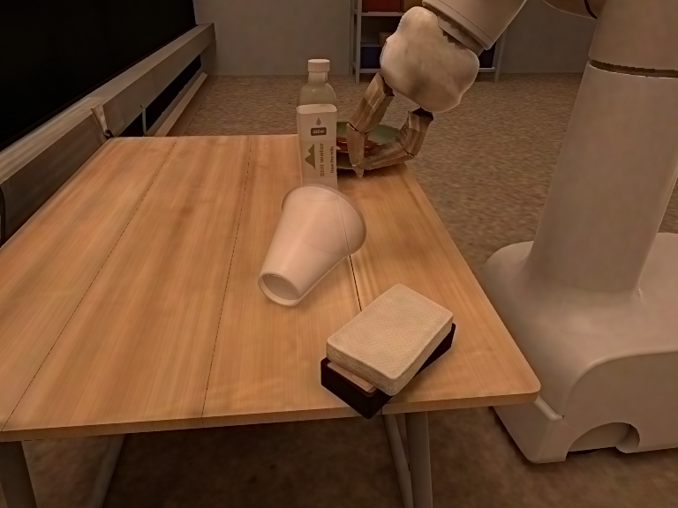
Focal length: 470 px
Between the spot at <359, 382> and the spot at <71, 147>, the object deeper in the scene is the spot at <71, 147>.
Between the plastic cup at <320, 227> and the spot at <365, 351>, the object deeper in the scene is the plastic cup at <320, 227>.
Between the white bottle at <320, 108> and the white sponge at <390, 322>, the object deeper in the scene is the white bottle.
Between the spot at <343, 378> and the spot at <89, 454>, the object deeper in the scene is the spot at <89, 454>.
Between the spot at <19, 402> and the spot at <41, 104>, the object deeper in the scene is the spot at <41, 104>.
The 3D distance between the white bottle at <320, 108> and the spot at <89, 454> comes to 75.3 cm.
